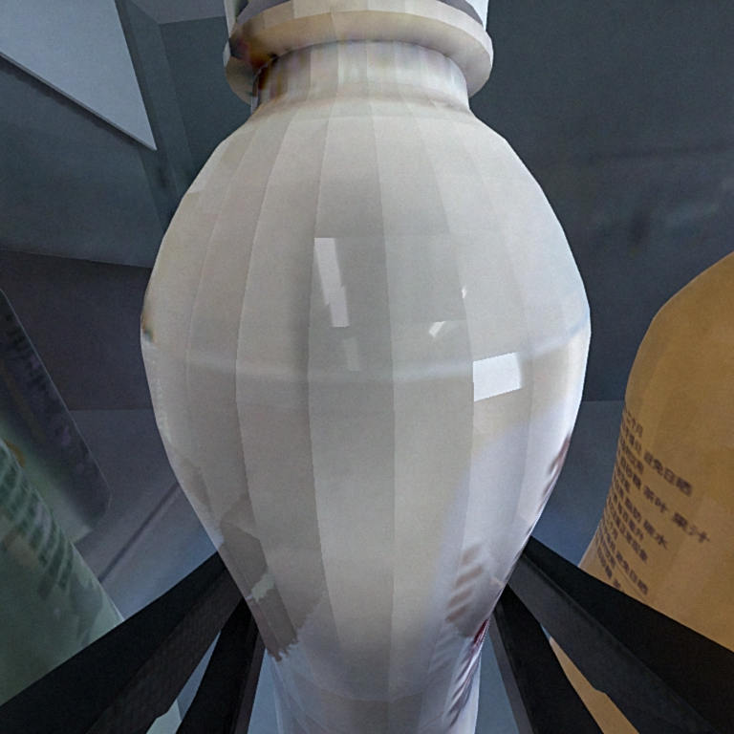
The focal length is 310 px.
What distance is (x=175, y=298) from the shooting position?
29mm

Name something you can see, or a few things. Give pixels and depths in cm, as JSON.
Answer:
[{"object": "pale milk tea bottle", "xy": [324, 295], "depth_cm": 2.3}]

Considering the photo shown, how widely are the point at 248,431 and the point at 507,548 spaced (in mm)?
31

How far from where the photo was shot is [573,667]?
4.58 inches

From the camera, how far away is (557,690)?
64 millimetres

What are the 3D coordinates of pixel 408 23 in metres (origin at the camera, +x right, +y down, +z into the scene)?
(0.004, -0.031, 0.028)

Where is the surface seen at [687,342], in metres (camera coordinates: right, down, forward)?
(0.070, -0.005, 0.067)

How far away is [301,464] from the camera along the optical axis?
0.025 meters

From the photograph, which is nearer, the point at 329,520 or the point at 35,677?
the point at 329,520

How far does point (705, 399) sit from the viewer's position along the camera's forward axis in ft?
0.207

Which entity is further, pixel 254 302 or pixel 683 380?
pixel 683 380

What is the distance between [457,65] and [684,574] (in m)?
0.115

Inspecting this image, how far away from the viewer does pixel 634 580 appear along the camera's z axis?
8.9 centimetres

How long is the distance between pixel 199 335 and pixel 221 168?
1.7 cm

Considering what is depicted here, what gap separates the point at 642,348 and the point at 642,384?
0.011 meters

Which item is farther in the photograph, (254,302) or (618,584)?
(618,584)

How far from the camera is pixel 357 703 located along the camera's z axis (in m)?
0.050

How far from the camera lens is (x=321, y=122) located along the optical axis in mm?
27
